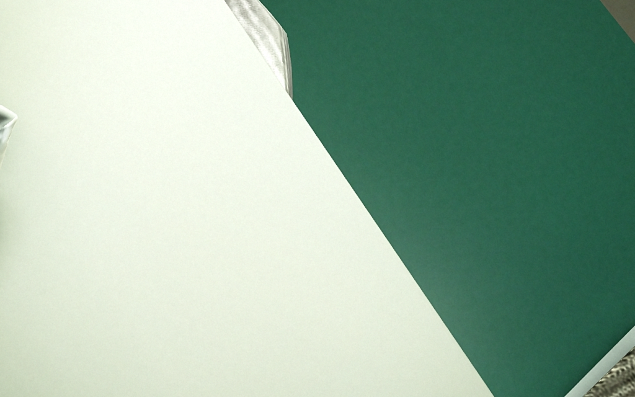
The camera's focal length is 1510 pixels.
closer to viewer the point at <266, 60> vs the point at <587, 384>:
The point at <266, 60>
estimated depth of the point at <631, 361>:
139 centimetres
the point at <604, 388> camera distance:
138 centimetres
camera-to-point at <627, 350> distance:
141 centimetres
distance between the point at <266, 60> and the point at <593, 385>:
45 centimetres
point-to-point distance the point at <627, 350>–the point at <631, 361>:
2 centimetres
